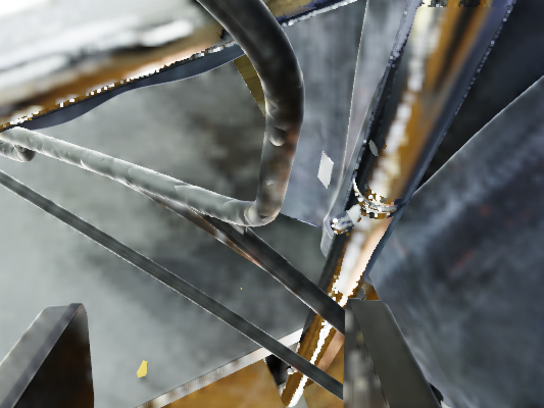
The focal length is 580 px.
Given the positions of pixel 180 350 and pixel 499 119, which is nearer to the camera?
pixel 499 119

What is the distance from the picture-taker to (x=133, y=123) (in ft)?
1.886

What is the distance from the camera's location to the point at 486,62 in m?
0.203

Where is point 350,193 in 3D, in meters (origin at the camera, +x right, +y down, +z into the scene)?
(0.031, -0.004, 0.233)

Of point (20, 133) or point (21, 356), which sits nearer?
point (21, 356)

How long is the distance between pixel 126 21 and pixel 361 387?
63 mm

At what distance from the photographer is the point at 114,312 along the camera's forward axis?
1.617ft

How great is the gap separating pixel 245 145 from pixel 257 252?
1.302 feet

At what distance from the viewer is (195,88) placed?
23.43 inches

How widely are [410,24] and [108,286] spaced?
0.415 m

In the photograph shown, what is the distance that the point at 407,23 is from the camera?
14.7 cm

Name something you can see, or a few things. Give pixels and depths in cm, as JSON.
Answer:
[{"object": "black hanger", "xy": [277, 87], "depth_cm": 9.3}]

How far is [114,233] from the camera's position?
0.524 meters

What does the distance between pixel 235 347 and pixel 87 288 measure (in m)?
0.139

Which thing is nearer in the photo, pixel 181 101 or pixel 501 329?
pixel 501 329

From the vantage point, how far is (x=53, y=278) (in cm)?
50.4

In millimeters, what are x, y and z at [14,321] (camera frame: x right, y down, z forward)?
(-217, 99, 487)

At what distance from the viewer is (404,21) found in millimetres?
150
